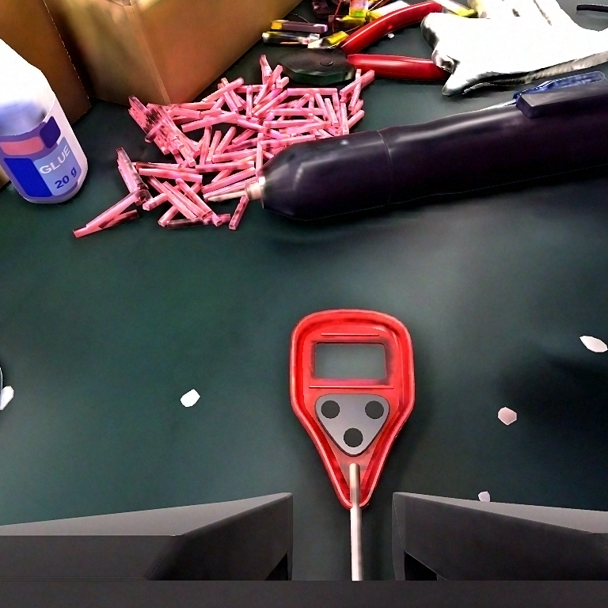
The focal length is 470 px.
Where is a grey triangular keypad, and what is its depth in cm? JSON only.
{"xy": [352, 420], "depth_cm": 15.9}
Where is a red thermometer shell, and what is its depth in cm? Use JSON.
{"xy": [386, 365], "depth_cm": 17.2}
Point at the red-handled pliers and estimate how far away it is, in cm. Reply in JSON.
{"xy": [320, 66], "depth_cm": 27.4}
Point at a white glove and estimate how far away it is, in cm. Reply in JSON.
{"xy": [502, 38], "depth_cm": 29.0}
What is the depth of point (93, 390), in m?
0.169
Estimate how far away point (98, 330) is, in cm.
18.3
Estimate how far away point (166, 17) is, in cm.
23.4
